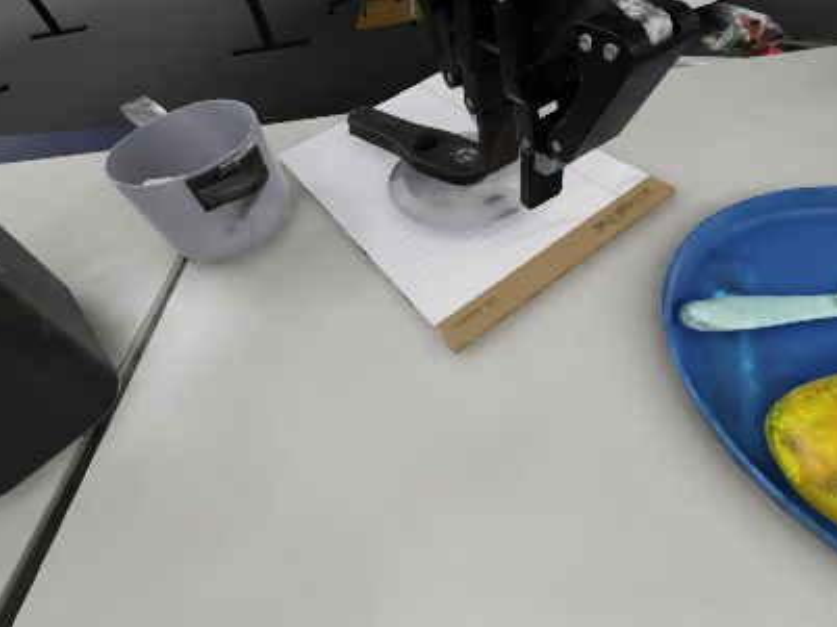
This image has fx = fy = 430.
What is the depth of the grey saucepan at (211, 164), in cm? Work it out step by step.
Actual size ≈ 10.8 cm
Edge pixels: (130, 201), (266, 140)
Size in pixels = √((266 − 130)² + (201 − 140)²) = 149 px
Distance = focal length × actual size ÷ size in pixels = 430 × 10.8 ÷ 149 = 31.2 cm
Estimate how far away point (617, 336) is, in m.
0.267
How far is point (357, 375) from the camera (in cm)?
27.7
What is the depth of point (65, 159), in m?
0.534
